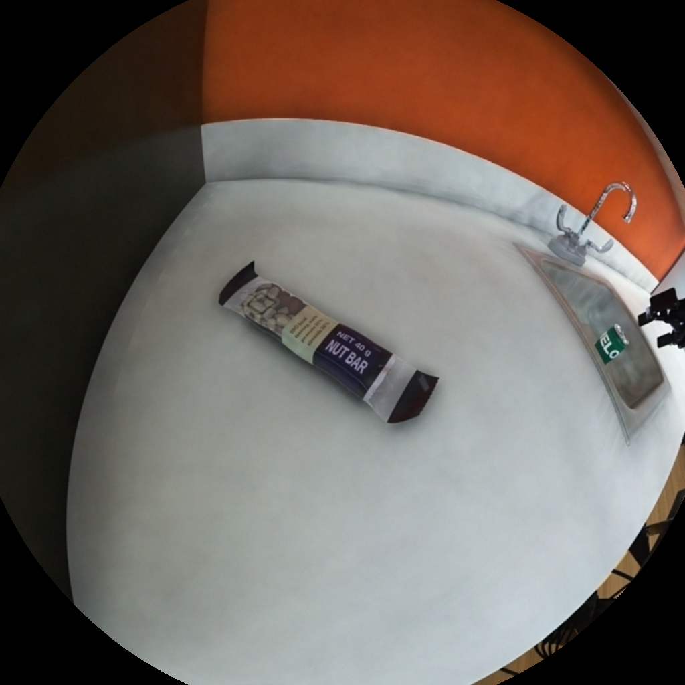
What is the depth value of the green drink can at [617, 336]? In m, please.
0.305
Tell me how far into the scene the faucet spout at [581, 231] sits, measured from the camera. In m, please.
0.361
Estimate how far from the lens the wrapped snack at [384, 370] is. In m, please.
0.148
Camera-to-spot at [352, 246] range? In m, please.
0.255
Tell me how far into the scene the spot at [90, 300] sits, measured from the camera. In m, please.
0.127
